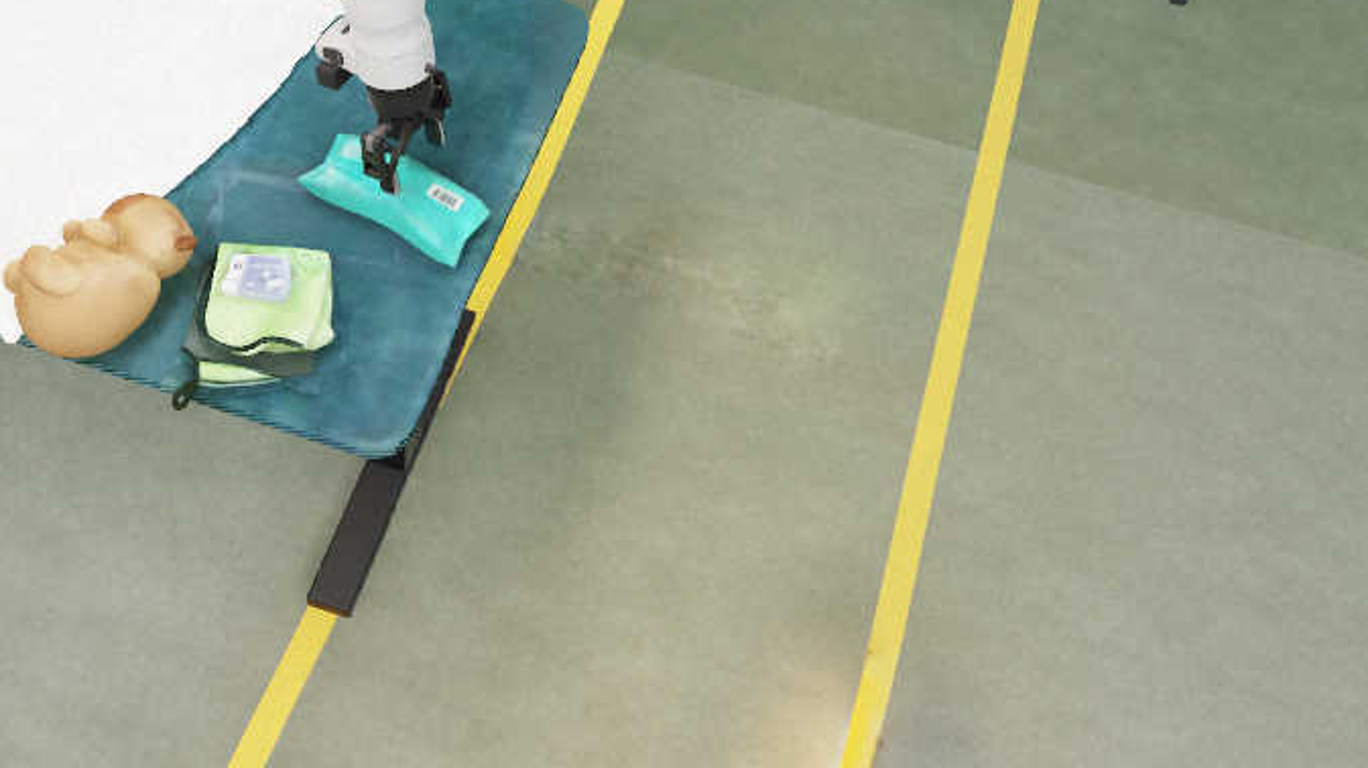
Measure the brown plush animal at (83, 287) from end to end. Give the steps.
Actual size ≈ 20.9 cm
Endpoints: (22, 330), (184, 219)
Size in pixels = √((184 - 22)² + (330 - 219)²) = 196 px
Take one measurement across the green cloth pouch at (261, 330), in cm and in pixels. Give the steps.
Actual size ≈ 16.5 cm
Endpoints: (189, 325), (333, 335)
Size in pixels = √((333 - 189)² + (335 - 325)²) = 144 px
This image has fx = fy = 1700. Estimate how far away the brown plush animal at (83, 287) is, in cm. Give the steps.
Depth = focal length · actual size / size in pixels = 1700 · 20.9 / 196 = 181.3 cm
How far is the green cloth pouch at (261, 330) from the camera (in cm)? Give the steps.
Depth = focal length · actual size / size in pixels = 1700 · 16.5 / 144 = 194.8 cm
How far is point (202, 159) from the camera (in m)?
2.074
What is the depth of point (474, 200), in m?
2.063
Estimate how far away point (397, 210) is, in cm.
202.3
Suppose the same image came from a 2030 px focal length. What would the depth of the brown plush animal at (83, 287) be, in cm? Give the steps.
Depth = focal length · actual size / size in pixels = 2030 · 20.9 / 196 = 216.5 cm
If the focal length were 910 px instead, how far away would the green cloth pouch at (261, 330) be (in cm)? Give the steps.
Depth = focal length · actual size / size in pixels = 910 · 16.5 / 144 = 104.3 cm
